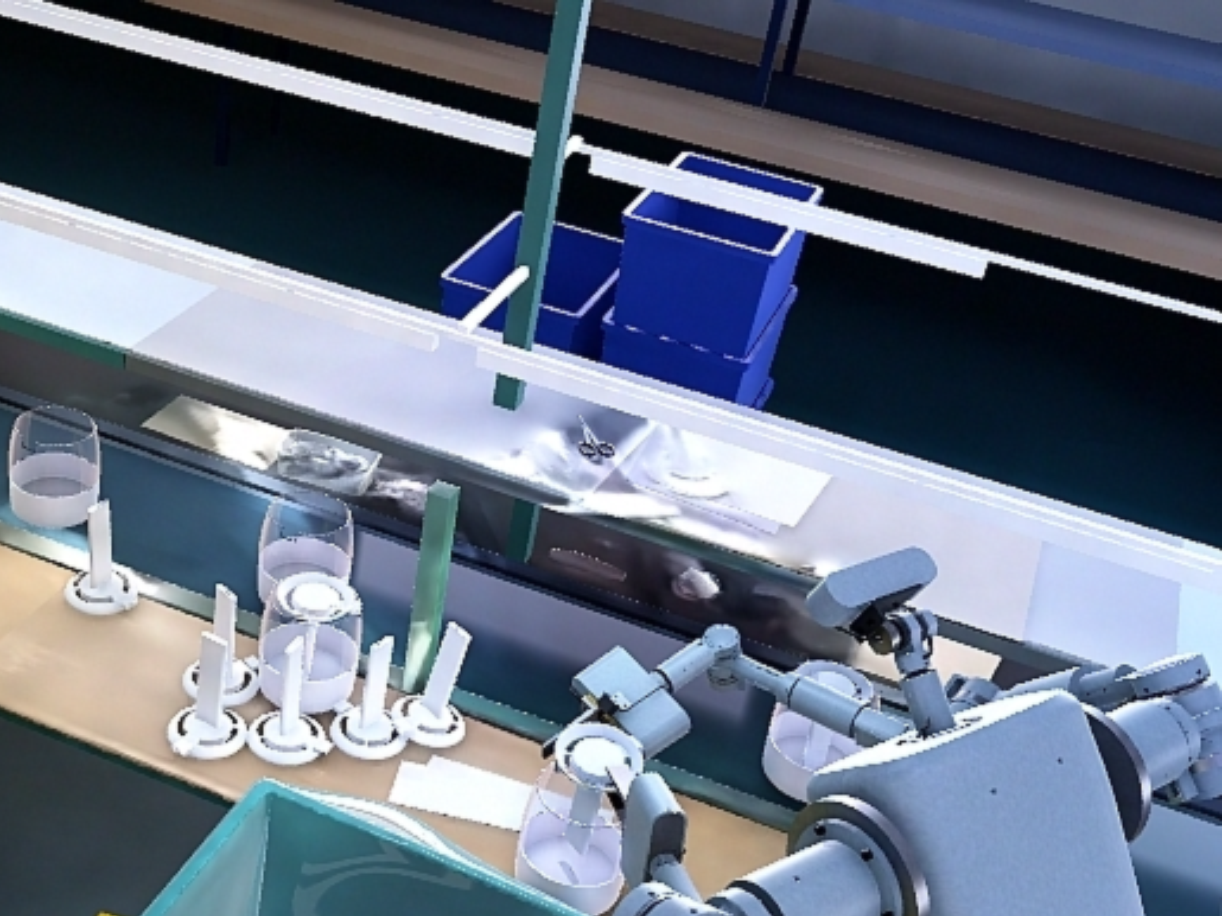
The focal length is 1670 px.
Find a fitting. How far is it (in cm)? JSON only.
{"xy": [309, 592], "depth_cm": 255.7}
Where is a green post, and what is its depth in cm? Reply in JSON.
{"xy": [437, 501], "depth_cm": 244.8}
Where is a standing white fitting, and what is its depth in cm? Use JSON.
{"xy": [366, 727], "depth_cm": 253.5}
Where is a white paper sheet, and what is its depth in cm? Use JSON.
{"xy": [492, 798], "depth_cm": 246.8}
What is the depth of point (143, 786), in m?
3.468
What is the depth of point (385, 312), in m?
2.338
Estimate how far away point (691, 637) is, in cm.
289.9
